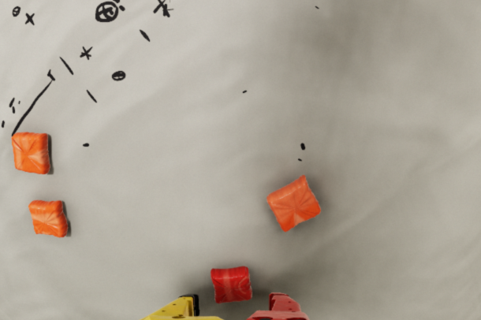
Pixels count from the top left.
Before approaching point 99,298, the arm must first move 0.08 meters left and 0.01 meters down.
